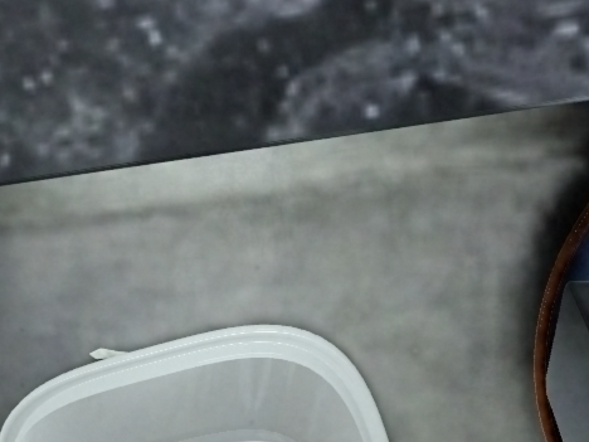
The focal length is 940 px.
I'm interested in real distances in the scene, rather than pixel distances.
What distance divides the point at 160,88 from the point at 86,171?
0.028 m

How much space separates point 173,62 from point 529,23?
0.084 m

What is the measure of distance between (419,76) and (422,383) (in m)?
0.197

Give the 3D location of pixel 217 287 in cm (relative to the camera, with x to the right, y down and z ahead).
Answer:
(-3.2, 2.7, 38.3)

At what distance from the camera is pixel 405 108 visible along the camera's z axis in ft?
0.732

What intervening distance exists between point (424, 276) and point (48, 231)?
0.154 meters

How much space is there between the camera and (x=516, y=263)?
37.5cm

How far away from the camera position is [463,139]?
1.183ft

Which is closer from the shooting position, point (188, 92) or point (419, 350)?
point (188, 92)

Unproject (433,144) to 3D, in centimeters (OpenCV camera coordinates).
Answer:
(5.4, -3.0, 36.2)

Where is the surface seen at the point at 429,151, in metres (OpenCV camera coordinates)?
(0.052, -0.027, 0.364)

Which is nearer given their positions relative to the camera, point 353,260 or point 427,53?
point 427,53

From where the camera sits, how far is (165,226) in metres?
0.378

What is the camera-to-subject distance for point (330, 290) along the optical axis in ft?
1.251

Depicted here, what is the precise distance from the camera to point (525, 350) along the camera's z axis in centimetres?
38.3

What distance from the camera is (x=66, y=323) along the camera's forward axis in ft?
1.276

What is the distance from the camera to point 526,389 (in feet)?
1.270

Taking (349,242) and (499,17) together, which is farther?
(349,242)

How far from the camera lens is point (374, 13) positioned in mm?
219

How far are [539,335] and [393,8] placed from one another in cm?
17.6
